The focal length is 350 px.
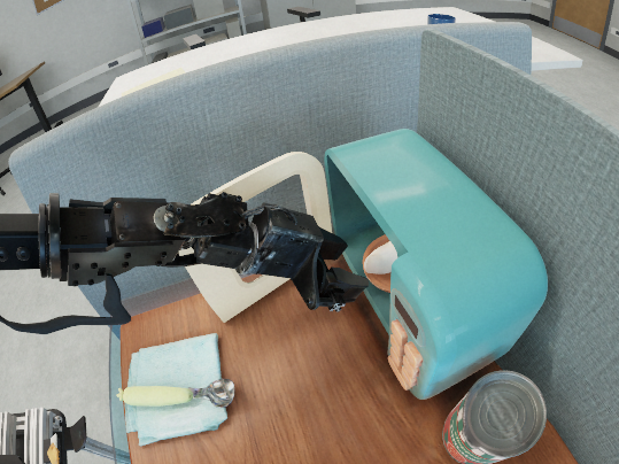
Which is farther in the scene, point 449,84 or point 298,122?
point 298,122

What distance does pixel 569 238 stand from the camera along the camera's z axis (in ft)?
0.614

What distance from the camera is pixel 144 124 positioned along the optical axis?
36.4 centimetres

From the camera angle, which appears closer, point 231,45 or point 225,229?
point 225,229

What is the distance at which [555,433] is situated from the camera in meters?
0.229

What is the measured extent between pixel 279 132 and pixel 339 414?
320 mm

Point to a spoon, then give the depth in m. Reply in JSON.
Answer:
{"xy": [221, 395], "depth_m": 0.313}

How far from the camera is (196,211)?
225 mm

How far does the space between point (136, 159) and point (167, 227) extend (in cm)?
23.1

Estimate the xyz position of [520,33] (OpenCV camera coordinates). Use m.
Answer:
(0.317, -0.313, 0.409)

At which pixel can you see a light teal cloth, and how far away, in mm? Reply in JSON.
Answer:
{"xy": [186, 360], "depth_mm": 347}

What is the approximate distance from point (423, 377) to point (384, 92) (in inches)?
13.55

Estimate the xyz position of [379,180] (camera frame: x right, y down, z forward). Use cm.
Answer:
(5.4, -4.0, 26.6)

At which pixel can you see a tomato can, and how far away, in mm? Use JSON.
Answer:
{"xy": [505, 414], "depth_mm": 198}

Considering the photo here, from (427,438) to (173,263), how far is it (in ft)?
0.845

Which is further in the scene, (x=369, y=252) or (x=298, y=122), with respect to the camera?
(x=298, y=122)

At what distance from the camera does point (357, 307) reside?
1.218 feet

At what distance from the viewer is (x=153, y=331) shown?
0.387 meters

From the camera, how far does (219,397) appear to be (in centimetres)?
31.1

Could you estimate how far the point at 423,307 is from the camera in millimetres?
193
